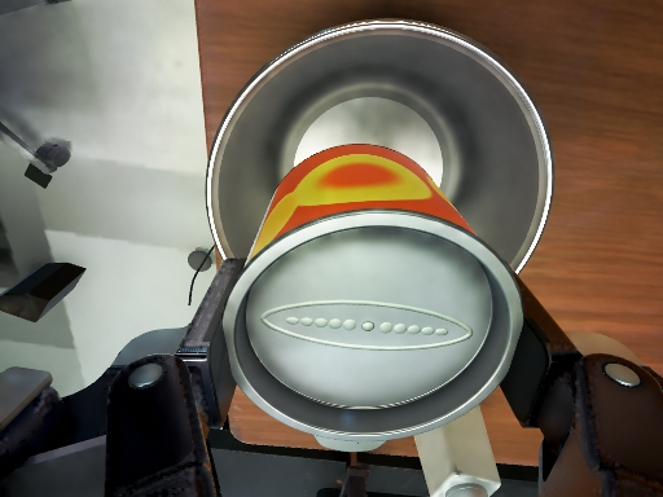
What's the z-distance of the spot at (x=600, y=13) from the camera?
Roughly 13.7 centimetres.
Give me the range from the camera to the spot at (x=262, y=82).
Roughly 10.6 centimetres.
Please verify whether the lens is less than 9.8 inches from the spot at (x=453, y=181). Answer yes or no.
Yes.
